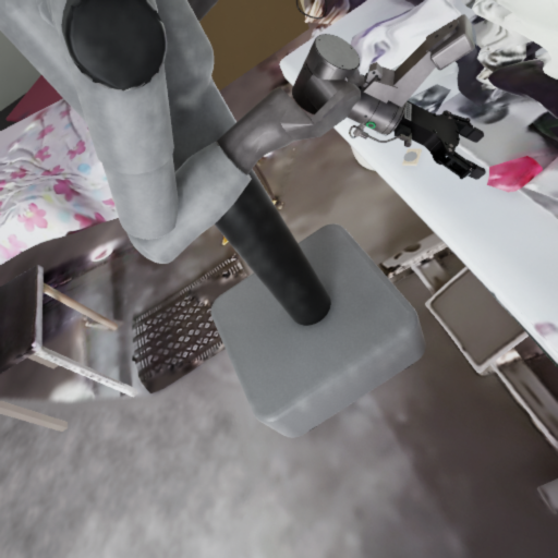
**Question:** Roughly how much farther back than the spot at x=380, y=29 is the dark stool at x=15, y=312?
a: 85.8 cm
b: 31.5 cm
c: 141.6 cm
d: 51.9 cm
**Answer:** d

**Question:** What depth would a depth sensor at the camera report for the black cloth at x=516, y=75?
a: 38.7 cm
b: 91.0 cm
c: 59.4 cm
d: 139.4 cm
**Answer:** c

**Question:** Between the black cloth at x=516, y=75 and the dark stool at x=15, y=312, what's the distance?
a: 325.3 cm
b: 105.7 cm
c: 153.7 cm
d: 223.6 cm
**Answer:** c

